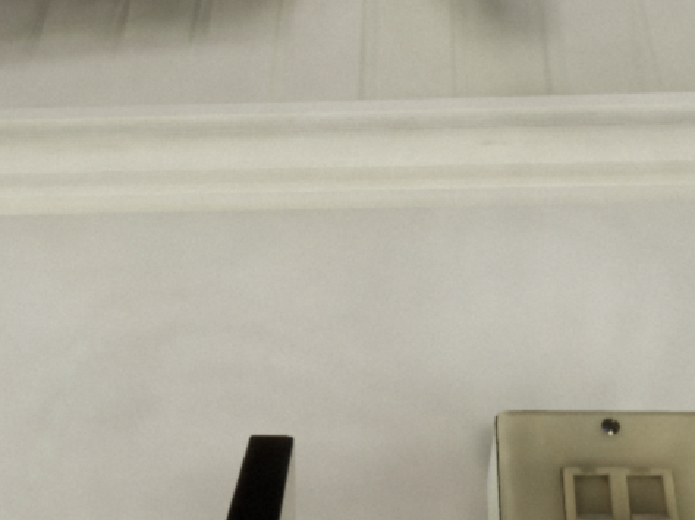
Question: The point at (37, 255): less than 1 metre from camera?
Answer: yes

Question: Is the point at (337, 451) or the point at (192, 261) the nearer one?
Answer: the point at (337, 451)

Question: What's the range from the camera to the point at (411, 356)?
Answer: 0.378 metres

Question: The point at (537, 482) or the point at (383, 65), which one's closer?
Answer: the point at (537, 482)

Question: How far does the camera sit from the point at (642, 482)?
Answer: 0.283 metres

Question: What is the distance between the point at (337, 451) and the point at (37, 255), measured point to point?
Answer: 0.171 metres

